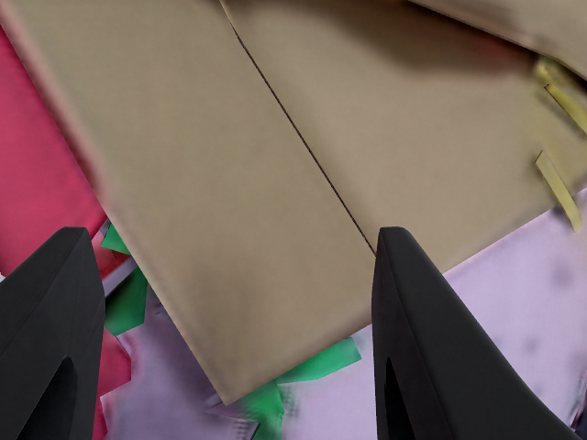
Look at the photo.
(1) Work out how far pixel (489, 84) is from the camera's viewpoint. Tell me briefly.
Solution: Close to 25 cm.
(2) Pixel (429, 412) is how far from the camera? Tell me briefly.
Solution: 6 cm from the camera.
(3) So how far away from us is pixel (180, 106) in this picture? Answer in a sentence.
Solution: The depth is 21 cm.
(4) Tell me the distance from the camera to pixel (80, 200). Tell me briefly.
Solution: Roughly 22 cm from the viewpoint.
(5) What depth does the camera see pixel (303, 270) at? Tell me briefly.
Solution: Close to 22 cm.
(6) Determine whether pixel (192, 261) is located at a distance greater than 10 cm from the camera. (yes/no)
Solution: Yes.
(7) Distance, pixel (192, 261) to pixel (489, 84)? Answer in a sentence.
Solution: That's roughly 12 cm.
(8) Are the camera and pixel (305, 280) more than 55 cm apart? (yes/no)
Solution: No.
